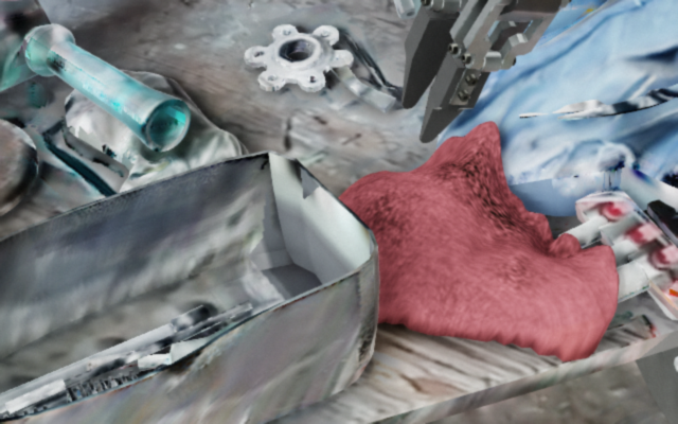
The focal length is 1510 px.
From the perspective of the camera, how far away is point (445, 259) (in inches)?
33.73

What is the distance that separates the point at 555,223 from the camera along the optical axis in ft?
2.985

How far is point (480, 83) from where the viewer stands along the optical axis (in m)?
0.740

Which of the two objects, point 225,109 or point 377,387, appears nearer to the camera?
point 377,387

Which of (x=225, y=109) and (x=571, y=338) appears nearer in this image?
(x=571, y=338)

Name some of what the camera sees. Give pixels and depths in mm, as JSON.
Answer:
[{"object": "clutch star plate", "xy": [314, 48], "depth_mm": 1023}, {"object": "curved grey strip", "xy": [376, 95], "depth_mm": 991}, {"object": "metal rod", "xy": [65, 385], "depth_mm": 812}, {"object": "red rag", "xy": [451, 223], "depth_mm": 868}]

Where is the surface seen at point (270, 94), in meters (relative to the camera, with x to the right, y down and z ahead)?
(-0.046, -0.078, 1.007)

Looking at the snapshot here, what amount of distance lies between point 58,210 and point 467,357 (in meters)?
0.279

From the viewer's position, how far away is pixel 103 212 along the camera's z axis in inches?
32.75

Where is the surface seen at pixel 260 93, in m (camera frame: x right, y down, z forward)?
(-0.053, -0.079, 1.009)

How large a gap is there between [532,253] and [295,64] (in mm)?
244

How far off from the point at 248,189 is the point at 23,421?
0.206 meters

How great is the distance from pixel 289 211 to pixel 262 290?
50 mm

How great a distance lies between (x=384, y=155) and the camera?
3.150 ft

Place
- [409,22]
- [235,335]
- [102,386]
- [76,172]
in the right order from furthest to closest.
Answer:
[409,22] > [76,172] > [102,386] > [235,335]

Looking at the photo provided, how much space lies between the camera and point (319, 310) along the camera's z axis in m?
0.773

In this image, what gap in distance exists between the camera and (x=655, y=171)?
86.3 cm

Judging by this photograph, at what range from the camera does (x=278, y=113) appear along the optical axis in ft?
3.260
